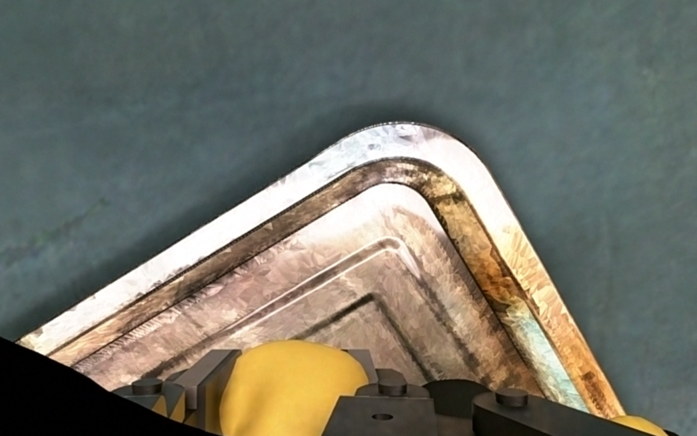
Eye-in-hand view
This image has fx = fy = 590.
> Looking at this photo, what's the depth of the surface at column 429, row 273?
Depth: 21.9 cm.
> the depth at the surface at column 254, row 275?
About 21.7 cm from the camera.
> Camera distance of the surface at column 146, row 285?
20.0 cm.
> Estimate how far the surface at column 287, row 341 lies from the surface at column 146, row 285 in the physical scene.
That's roughly 10.7 cm.
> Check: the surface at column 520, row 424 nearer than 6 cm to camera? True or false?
False
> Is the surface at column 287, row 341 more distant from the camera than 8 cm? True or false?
True
